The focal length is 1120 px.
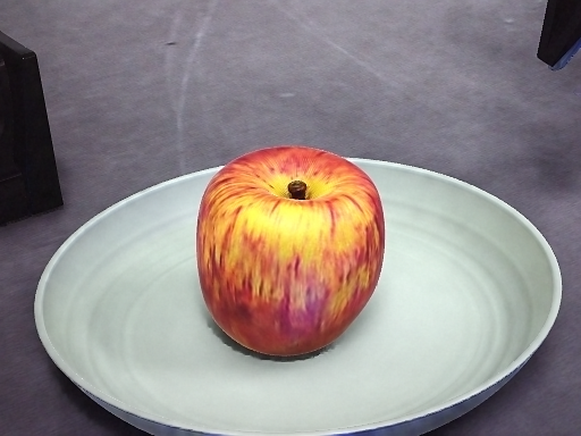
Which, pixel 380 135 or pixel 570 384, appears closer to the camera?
pixel 570 384

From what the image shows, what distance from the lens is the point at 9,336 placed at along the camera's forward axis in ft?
1.46

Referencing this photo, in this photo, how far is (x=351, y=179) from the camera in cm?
40.6

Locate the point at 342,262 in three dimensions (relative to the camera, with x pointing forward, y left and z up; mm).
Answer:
(390, -18, -16)

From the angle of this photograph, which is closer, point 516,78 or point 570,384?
point 570,384

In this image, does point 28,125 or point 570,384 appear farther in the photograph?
point 28,125

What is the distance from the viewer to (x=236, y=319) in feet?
1.32

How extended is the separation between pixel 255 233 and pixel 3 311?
0.14 meters

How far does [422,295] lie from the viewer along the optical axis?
449mm

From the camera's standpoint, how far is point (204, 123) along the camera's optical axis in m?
0.62

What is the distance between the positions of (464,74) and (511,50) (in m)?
0.05

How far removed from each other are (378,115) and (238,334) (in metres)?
0.24

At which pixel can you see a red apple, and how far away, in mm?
[319,235], 384 mm

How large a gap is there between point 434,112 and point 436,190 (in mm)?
137

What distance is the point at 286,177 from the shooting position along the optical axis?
41.5 cm

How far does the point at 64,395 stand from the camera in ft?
1.35

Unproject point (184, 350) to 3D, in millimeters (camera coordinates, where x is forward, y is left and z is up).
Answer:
(424, 40, -50)

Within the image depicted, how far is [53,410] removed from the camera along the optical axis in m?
0.40
